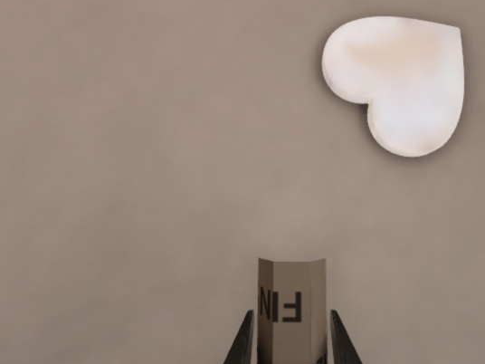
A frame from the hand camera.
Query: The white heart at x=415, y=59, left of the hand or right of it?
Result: Right, as far as I can tell.
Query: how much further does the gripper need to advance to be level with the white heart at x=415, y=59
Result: I'd say 4.4 inches.
